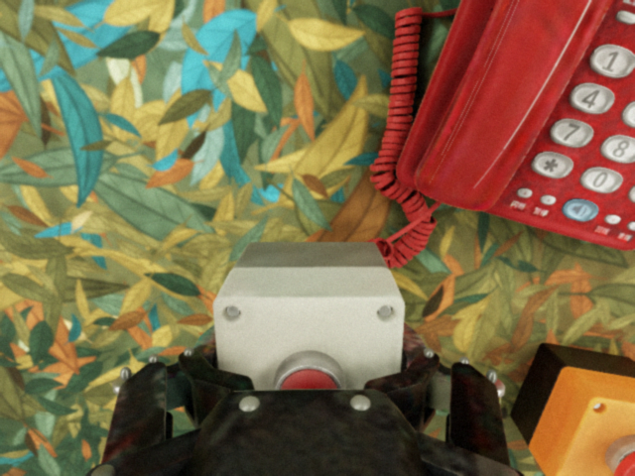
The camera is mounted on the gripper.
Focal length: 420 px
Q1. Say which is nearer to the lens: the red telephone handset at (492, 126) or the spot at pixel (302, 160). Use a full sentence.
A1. Of the red telephone handset at (492, 126) and the spot at pixel (302, 160), the camera is closer to the red telephone handset at (492, 126).

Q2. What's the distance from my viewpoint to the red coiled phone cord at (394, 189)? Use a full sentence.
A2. From the lens, the red coiled phone cord at (394, 189) is about 25.6 cm away.

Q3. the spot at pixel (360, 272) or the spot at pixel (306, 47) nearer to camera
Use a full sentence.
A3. Of the spot at pixel (360, 272) and the spot at pixel (306, 47), the camera is closer to the spot at pixel (360, 272).

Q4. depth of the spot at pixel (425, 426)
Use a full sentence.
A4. Measured from the camera, the spot at pixel (425, 426) is 16.4 cm away.

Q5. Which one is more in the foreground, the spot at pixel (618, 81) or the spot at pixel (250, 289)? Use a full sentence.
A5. The nearer to the camera, of the spot at pixel (618, 81) and the spot at pixel (250, 289), is the spot at pixel (250, 289).

